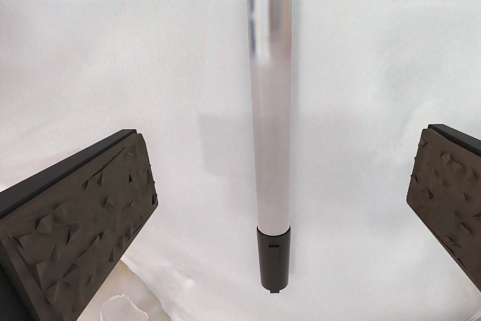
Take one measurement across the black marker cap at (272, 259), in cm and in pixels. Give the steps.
True size ≈ 1.5 cm
Endpoints: (258, 259), (289, 259)
Size in the image = 289 - 258 = 31 px
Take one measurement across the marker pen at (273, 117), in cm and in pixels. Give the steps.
True size ≈ 1.5 cm
Endpoints: (251, 117), (290, 117)
Size in the image = 290 - 251 = 39 px
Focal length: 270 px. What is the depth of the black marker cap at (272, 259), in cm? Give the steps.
Distance = focal length × true size / size in the image = 270 × 1.5 / 31 = 13.1 cm
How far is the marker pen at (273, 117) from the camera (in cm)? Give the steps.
Distance = focal length × true size / size in the image = 270 × 1.5 / 39 = 10.4 cm
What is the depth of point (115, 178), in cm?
6.4
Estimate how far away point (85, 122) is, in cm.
11.0
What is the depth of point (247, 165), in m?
0.118
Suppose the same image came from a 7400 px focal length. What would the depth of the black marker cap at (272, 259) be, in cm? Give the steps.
Distance = focal length × true size / size in the image = 7400 × 1.5 / 31 = 358.1 cm
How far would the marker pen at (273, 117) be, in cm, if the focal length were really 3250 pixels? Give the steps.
Distance = focal length × true size / size in the image = 3250 × 1.5 / 39 = 125.0 cm
